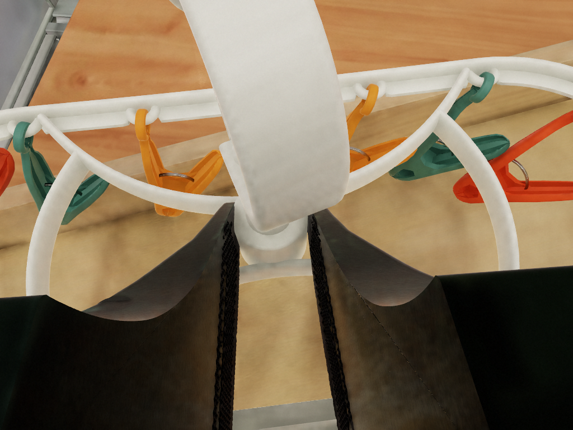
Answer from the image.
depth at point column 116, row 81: 15 in
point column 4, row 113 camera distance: 7 in
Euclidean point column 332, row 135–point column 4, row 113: 6 in
